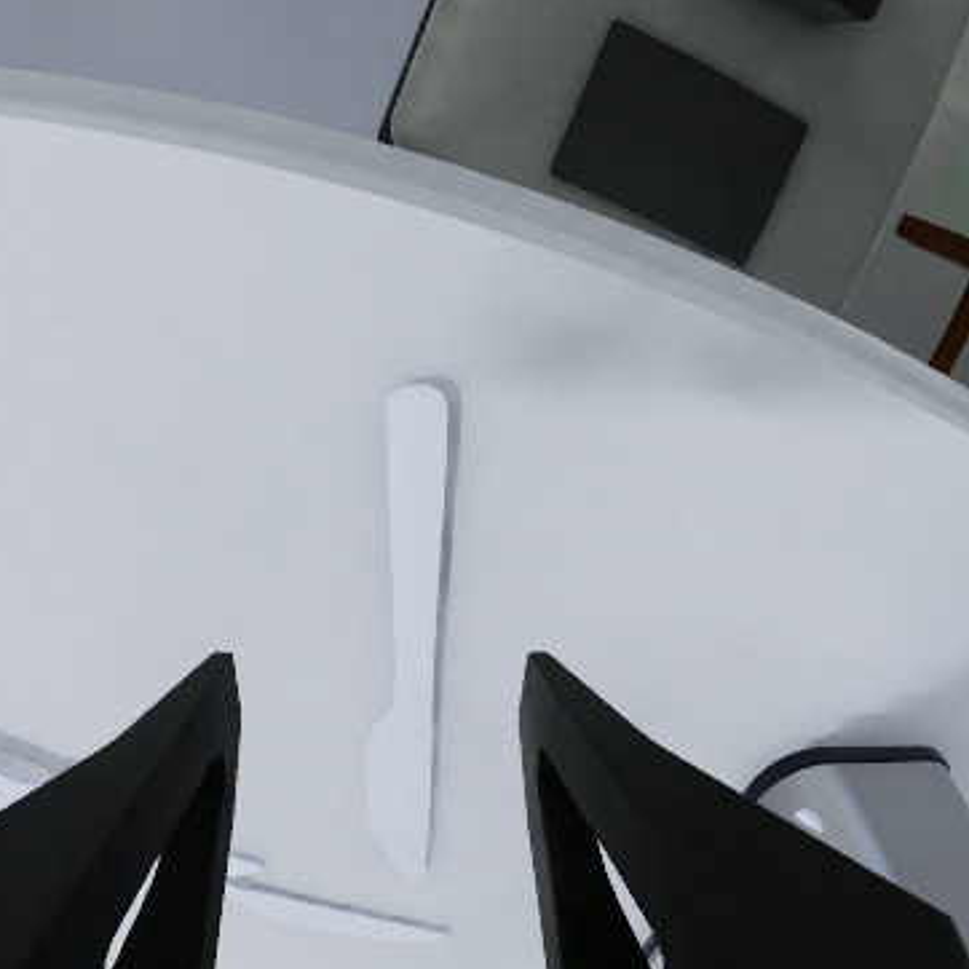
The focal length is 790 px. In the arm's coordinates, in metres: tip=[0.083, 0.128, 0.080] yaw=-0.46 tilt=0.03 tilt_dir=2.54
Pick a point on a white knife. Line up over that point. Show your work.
White knife: pixel (421, 525)
Where the gripper would land: (386, 502)
Error right in the picture ≈ 0.007 m
Error up in the picture ≈ -0.003 m
Picture right, in the arm's axes = (cos(yaw), sin(yaw)) = (cos(-0.46), sin(-0.46)) = (0.896, -0.444)
Picture up, in the arm's axes = (-sin(yaw), cos(yaw)) = (0.444, 0.896)
Move = error right × picture right + error up × picture up = 0.007 × (0.896, -0.444) + (-0.003) × (0.444, 0.896) = (0.005, -0.006) m
Goal = tip + move = (0.083, 0.128) + (0.005, -0.006) = (0.088, 0.122) m
Distance to move = √(0.005² + (-0.006)²) = 0.008 m
Lined up already (within 0.02 m)? 0.008 < 0.02, so yes
